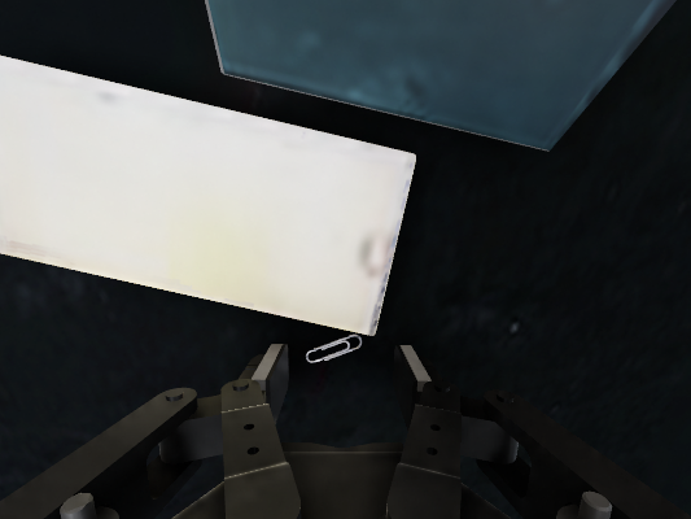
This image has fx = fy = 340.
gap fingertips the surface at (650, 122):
170 millimetres
